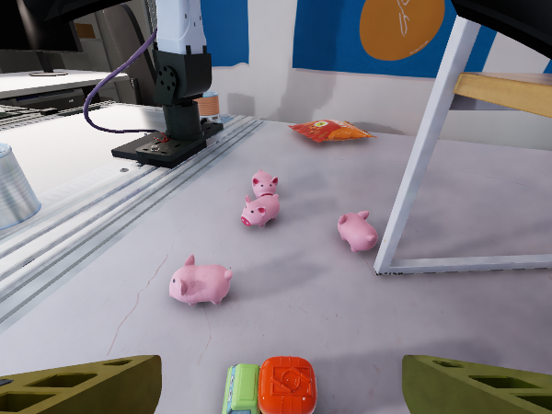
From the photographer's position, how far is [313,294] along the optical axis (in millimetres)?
217

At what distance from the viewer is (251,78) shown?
0.722m

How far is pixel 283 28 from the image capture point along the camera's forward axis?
0.640m

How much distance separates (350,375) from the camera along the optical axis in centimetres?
16.5

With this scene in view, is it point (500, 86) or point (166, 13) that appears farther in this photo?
point (166, 13)

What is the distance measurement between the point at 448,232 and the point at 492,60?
52.7 cm

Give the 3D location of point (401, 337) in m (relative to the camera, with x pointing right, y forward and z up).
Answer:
(0.092, 0.188, -0.096)

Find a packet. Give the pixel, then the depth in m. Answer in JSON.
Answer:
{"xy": [339, 131], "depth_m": 0.539}

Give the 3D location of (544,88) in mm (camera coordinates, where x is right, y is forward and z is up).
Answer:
(109, 107, 48)

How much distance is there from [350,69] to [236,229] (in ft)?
1.860

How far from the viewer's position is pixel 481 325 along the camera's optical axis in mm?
198

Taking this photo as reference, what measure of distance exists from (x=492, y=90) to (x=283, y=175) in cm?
30.0

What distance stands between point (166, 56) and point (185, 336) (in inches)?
15.60

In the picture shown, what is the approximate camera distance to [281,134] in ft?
1.955

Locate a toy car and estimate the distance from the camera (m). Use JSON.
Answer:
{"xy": [275, 391], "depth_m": 0.123}

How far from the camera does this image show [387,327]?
19.4cm

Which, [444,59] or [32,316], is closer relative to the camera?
[444,59]

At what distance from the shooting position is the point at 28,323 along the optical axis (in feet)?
0.613

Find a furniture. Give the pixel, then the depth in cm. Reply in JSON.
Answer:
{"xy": [452, 92], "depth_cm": 15.4}

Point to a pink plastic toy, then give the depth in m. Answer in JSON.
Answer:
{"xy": [357, 229], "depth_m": 0.252}
